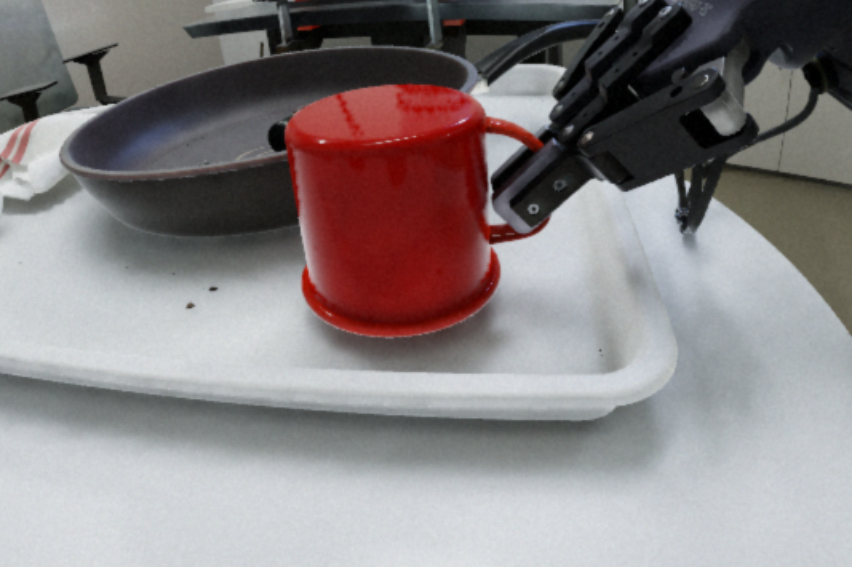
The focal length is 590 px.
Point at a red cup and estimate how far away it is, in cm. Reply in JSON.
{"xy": [381, 210], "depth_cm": 20.7}
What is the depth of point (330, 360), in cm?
23.9
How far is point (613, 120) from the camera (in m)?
0.187
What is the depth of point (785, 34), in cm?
16.1
